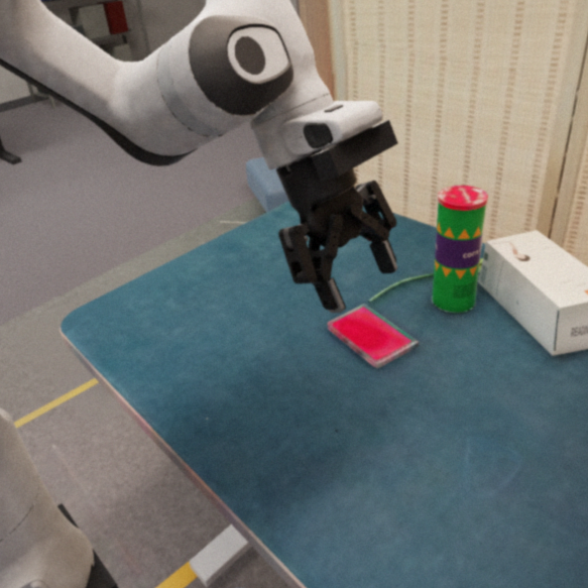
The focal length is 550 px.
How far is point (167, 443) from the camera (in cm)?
74.9
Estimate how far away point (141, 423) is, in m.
0.797
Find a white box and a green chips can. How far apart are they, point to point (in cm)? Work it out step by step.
White box: pixel (534, 277), depth ~ 84.2 cm
Green chips can: pixel (462, 263), depth ~ 87.5 cm
Gap across the image ~ 10.0 cm
Depth gap = 87.5 - 84.2 = 3.3 cm
Distance = sqrt(gap across the image**2 + depth gap**2) = sqrt(10.0**2 + 3.3**2) = 10.5 cm
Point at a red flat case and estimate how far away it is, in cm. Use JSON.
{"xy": [365, 323], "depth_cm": 91.4}
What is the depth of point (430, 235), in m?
1.156
